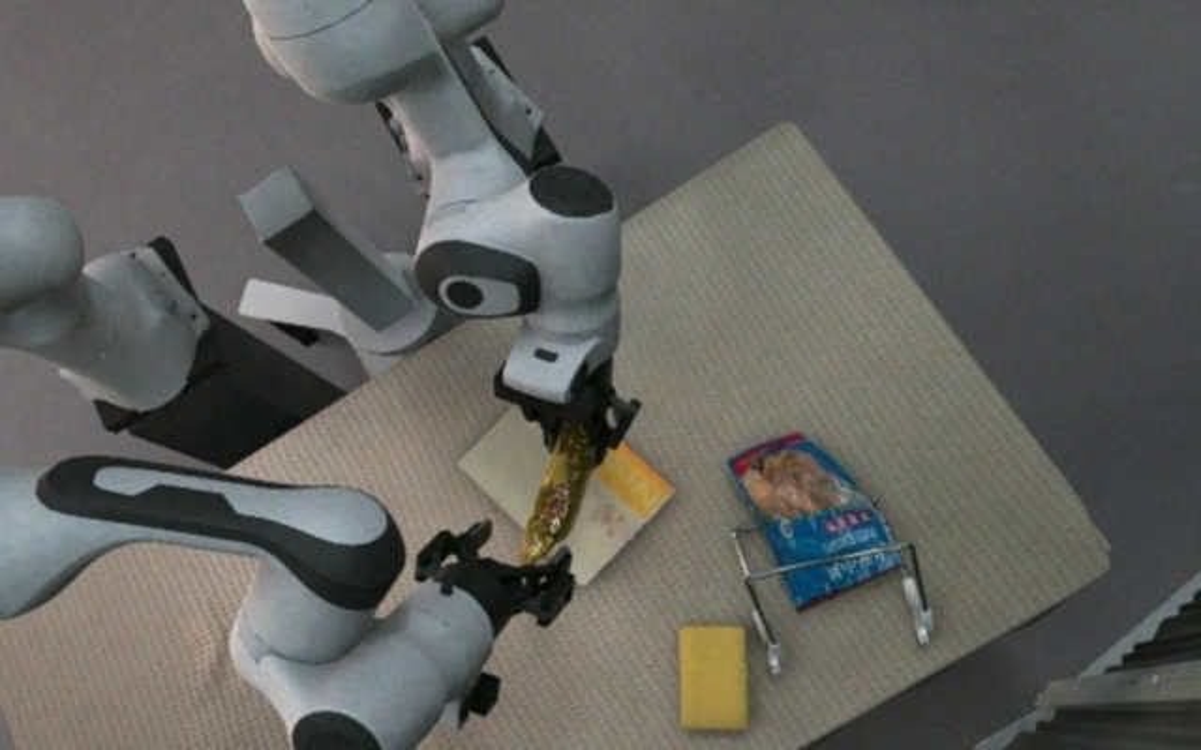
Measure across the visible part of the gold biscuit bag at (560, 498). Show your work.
Physical size ≈ 4.7 cm
Endpoints: (538, 491), (581, 506)
Size in the image = sqrt((581 - 538)^2 + (506 - 491)^2) = 46 px
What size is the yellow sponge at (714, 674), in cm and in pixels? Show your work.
Physical size ≈ 10.6 cm
Endpoints: (714, 626), (714, 729)
Size in the image = 729 - 626 = 103 px
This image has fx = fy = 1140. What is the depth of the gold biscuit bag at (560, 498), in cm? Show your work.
Distance from the camera = focal length * physical size / size in the image = 1140 * 4.7 / 46 = 116.5 cm
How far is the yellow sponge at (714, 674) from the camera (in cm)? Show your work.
Distance from the camera = focal length * physical size / size in the image = 1140 * 10.6 / 103 = 117.3 cm
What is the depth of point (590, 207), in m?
0.940
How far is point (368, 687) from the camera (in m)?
0.833
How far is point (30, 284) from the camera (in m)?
1.107
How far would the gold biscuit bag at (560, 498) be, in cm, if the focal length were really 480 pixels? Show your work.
Distance from the camera = focal length * physical size / size in the image = 480 * 4.7 / 46 = 49.0 cm
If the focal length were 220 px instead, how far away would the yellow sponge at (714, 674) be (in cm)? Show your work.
Distance from the camera = focal length * physical size / size in the image = 220 * 10.6 / 103 = 22.6 cm
